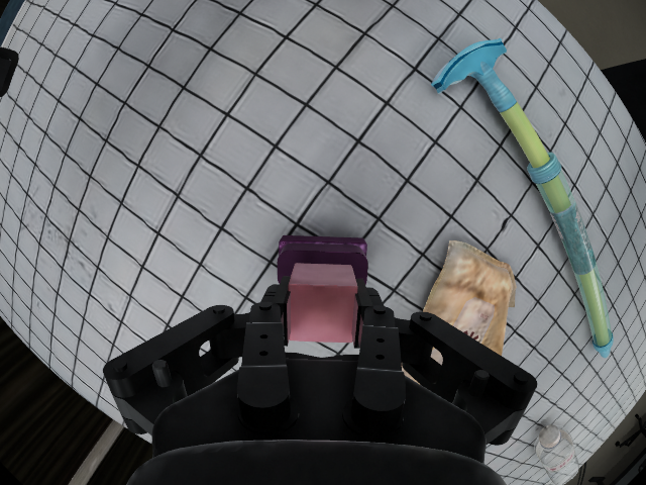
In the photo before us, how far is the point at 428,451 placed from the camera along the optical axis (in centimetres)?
2.9

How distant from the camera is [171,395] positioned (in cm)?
7.1

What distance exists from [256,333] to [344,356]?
1.13 inches

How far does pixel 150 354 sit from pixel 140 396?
0.048 feet

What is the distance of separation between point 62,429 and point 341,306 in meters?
0.84

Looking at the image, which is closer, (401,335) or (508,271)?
(401,335)

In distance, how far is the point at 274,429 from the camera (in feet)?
0.18

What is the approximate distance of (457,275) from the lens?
8.32 inches

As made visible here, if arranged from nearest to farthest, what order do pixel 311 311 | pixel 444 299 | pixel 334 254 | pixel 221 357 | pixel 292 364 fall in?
pixel 292 364 → pixel 221 357 → pixel 311 311 → pixel 334 254 → pixel 444 299

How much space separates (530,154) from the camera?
19.0 centimetres

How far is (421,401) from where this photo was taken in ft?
0.22

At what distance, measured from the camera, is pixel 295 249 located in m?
0.19

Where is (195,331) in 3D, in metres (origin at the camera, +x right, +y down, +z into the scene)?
(-0.045, 0.031, 0.094)

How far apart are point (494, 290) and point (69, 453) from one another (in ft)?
3.13

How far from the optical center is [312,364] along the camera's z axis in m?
0.08

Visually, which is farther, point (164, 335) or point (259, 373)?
point (164, 335)

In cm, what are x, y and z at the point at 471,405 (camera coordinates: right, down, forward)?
(4.4, 4.8, 7.0)
